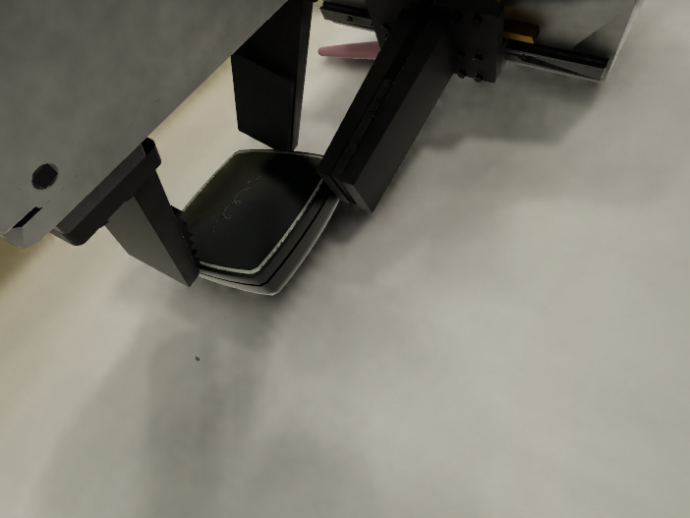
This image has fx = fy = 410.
<question>how much deeper in the frame is the surface at (x=258, y=125) than the surface at (x=535, y=239)
Measure in centimetres. A rough figure will do. Spell it out.</question>
<answer>four centimetres</answer>
<question>Find the distance between the black makeup compact @ (x=255, y=235) and the camera. Measure in centimetres. A rough figure will do. Spell it out.</question>
<answer>sixteen centimetres</answer>
<question>I need the depth offset of the surface at (x=126, y=254) relative to the surface at (x=44, y=172), please. Measure in centimetres. A rough figure will do. Spell it out.</question>
<answer>sixteen centimetres</answer>
<question>What depth does the camera see the surface at (x=439, y=259) at? Measure in centimetres. A rough figure will do. Spell it out.</question>
<answer>sixteen centimetres</answer>
<question>Between the surface at (x=489, y=437) and the surface at (x=82, y=346), what's closest to the camera?</question>
<answer>the surface at (x=489, y=437)</answer>
